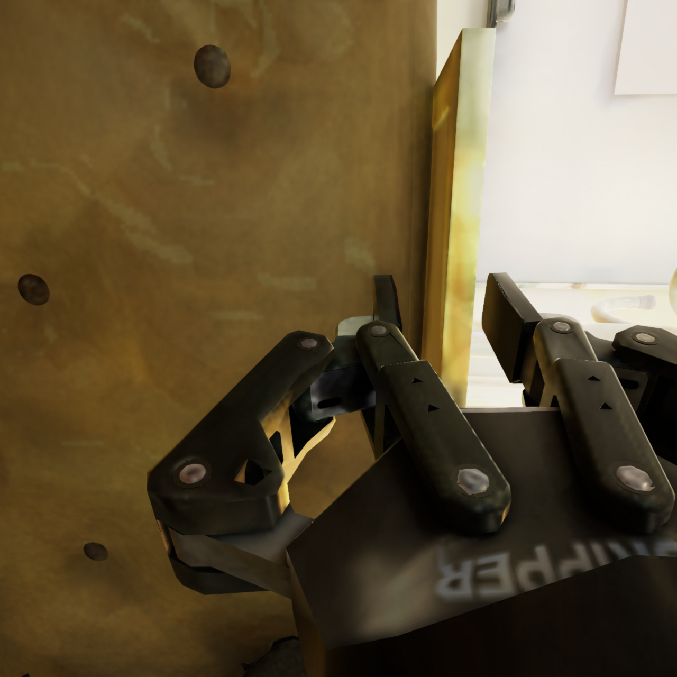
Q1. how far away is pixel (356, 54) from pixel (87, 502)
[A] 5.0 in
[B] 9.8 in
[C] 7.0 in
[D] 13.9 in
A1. [B]

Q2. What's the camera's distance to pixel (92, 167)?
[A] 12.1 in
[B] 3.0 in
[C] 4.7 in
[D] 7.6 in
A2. [D]

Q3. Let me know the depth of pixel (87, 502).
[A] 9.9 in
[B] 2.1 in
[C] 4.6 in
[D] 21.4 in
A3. [A]

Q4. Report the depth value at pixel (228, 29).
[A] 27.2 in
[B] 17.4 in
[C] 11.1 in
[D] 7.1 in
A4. [D]

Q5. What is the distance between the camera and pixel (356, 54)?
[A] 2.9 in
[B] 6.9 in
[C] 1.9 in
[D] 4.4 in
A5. [B]

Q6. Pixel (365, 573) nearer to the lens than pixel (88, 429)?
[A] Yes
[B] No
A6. [A]

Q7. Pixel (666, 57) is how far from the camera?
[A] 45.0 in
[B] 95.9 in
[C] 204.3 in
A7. [A]

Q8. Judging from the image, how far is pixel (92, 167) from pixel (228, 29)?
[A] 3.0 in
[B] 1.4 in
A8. [A]

